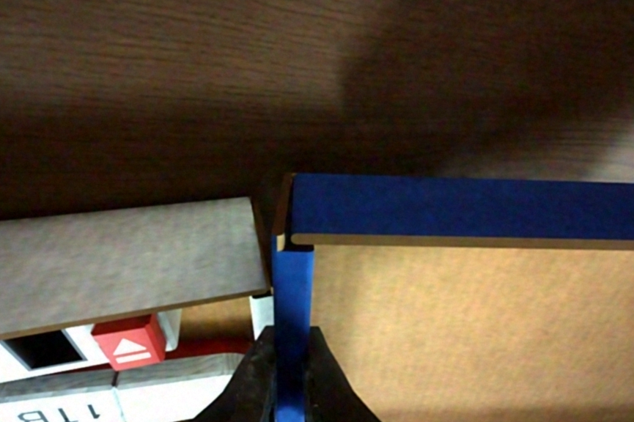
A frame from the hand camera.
Tell me the sideways offset of point <605, 276> relative to the end effector. I need it in centimeters. Roughly is fine. Answer in JSON. Count right as positive.
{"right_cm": 13}
Which of point <259, 135> and point <225, 249> sits nearer to my fingertips? Answer in JSON.
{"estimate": "point <225, 249>"}
What depth would a depth sensor at the camera report for point <605, 276> (centimeters)? Roughly is fine. Answer in JSON.
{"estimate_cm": 11}
